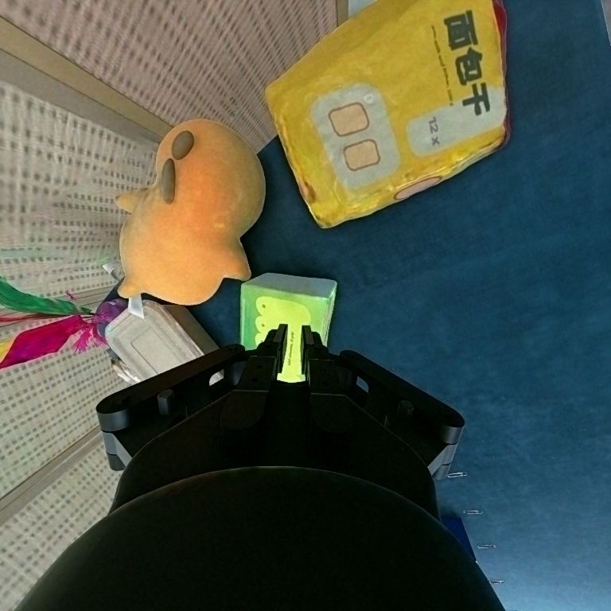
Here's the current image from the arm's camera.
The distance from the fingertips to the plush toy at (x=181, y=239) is 14 cm.
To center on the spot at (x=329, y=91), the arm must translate right.
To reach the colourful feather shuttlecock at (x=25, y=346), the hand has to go left.
